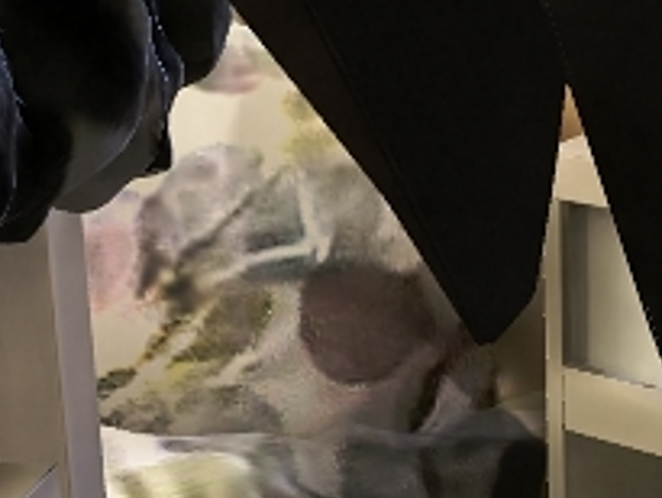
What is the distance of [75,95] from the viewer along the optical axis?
18.77 inches

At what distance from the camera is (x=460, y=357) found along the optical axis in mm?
1683

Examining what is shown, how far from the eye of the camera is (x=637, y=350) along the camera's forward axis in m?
1.406

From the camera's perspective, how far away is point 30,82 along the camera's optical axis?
0.478 meters

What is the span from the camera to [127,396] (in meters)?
1.670

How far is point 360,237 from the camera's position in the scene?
5.671 ft

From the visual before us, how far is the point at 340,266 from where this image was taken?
1.729 metres

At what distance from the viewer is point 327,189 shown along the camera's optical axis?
1.740m

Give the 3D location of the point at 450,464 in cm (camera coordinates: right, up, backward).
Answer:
(10.6, -19.0, -157.7)

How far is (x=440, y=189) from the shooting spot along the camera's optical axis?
0.806ft
